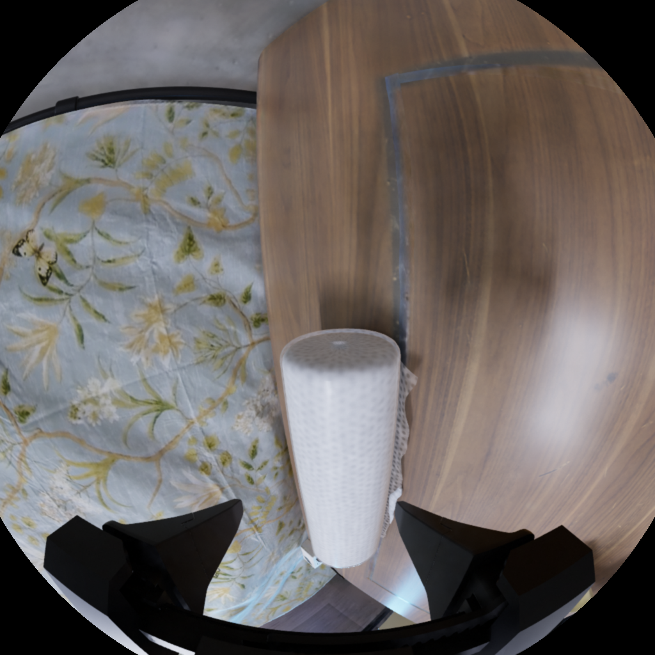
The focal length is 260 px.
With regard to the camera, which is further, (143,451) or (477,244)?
(143,451)

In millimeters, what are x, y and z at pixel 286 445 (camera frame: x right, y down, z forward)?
(-93, 269, 548)

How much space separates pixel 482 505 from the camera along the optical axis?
22.8 cm

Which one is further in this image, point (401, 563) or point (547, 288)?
point (401, 563)

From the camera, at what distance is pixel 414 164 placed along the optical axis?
0.655 feet

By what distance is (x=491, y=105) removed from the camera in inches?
5.05

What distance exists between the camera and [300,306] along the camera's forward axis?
0.38 metres

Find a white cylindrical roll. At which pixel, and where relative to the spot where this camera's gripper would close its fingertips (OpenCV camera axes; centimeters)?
(351, 433), offset (2.6, -0.6, 10.0)

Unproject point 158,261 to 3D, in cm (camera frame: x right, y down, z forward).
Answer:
(-24.7, -9.7, 31.7)

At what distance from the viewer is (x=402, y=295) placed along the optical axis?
0.25 m

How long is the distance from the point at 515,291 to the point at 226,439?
19.10 inches

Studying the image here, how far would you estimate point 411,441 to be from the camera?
0.29 metres

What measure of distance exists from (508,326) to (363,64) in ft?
1.04

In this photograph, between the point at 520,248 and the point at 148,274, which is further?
the point at 148,274

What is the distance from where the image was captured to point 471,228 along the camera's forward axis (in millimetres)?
184

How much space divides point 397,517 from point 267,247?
0.39m

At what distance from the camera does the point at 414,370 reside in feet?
0.87

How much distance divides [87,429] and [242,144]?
526 millimetres
